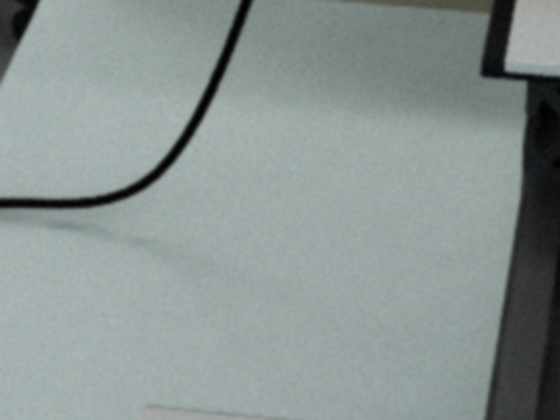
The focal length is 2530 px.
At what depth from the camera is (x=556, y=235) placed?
83.2cm

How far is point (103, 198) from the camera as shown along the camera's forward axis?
40.99 inches

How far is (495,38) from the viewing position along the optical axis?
0.830 m

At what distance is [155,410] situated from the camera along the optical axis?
2.494ft

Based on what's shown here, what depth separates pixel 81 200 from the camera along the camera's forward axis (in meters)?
1.045
